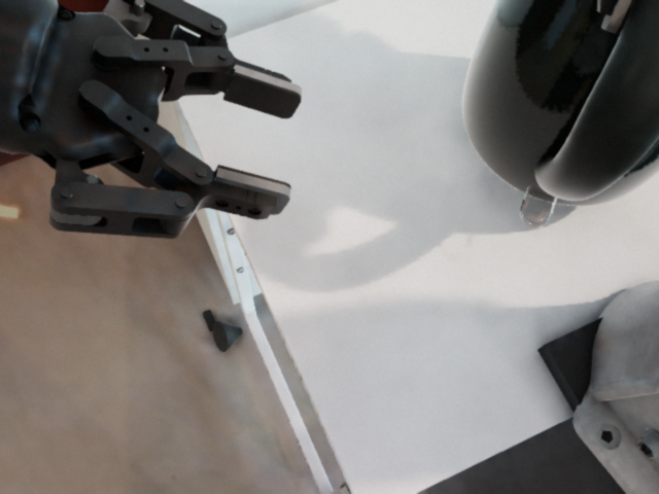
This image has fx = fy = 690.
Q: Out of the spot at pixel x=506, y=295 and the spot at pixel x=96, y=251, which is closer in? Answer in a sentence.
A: Of the spot at pixel x=506, y=295 and the spot at pixel x=96, y=251, the shallower in depth is the spot at pixel x=506, y=295.
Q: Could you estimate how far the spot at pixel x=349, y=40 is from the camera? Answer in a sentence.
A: The spot at pixel x=349, y=40 sits 601 mm from the camera.
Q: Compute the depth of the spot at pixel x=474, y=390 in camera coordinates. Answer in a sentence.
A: The camera sees the spot at pixel x=474, y=390 at a depth of 491 mm.
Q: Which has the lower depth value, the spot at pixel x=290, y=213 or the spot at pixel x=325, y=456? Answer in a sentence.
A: Of the spot at pixel x=290, y=213 and the spot at pixel x=325, y=456, the one in front from the camera's view is the spot at pixel x=290, y=213.
